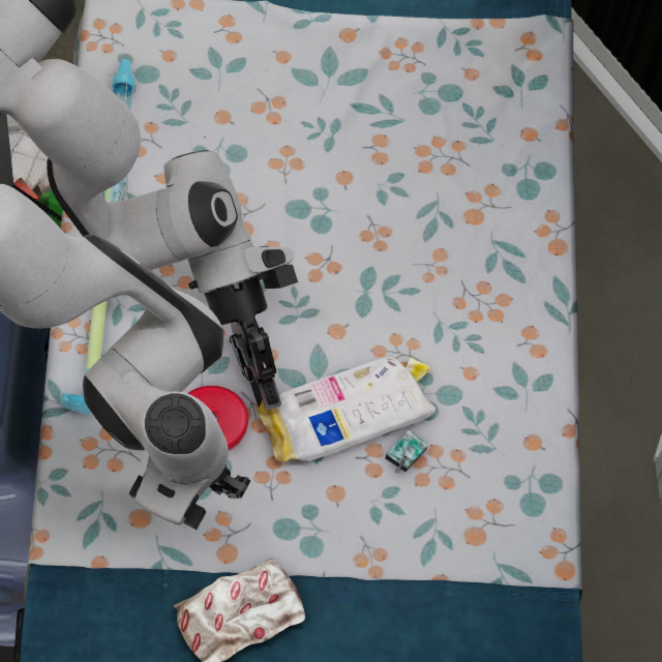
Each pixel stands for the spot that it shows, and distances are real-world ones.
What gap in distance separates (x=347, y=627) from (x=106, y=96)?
760 mm

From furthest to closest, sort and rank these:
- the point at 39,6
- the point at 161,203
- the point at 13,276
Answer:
1. the point at 161,203
2. the point at 39,6
3. the point at 13,276

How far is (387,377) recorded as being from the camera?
3.176 meters

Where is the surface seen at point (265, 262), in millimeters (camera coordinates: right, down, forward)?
(-86, -90, 3114)

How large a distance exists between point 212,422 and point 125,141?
36.1cm

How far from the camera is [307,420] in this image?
10.298 ft

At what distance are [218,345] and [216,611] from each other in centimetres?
41.4

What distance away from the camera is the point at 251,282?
122.58 inches

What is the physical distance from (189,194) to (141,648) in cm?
57.8

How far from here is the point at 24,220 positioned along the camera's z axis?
2506 millimetres

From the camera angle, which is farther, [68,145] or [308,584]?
[308,584]

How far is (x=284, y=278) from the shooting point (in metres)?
3.110

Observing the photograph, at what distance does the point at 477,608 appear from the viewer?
10.069ft

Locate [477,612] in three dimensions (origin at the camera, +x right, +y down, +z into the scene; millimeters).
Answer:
(189, 364, 3066)

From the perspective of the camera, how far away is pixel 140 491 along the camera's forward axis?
2.826 metres

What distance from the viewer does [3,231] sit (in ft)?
8.170

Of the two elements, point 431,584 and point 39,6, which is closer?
point 39,6
